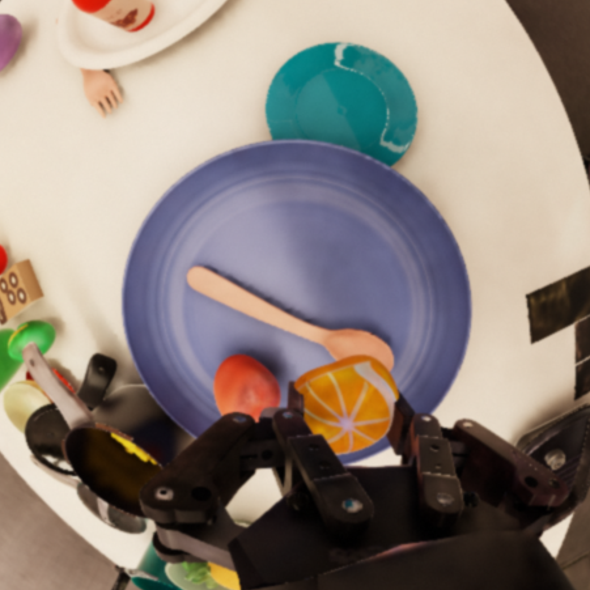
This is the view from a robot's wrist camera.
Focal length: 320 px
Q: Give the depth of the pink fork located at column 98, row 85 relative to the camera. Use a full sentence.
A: Seen from the camera, the pink fork located at column 98, row 85 lies at a depth of 19.1cm.
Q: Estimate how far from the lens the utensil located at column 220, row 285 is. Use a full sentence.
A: The camera sees the utensil located at column 220, row 285 at a depth of 22.4cm.
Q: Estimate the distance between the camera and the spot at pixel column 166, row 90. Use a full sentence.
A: The camera is separated from the spot at pixel column 166, row 90 by 19.7cm.
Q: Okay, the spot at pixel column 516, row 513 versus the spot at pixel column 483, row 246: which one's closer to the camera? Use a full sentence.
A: Between the spot at pixel column 516, row 513 and the spot at pixel column 483, row 246, the one that comes first in depth is the spot at pixel column 516, row 513.
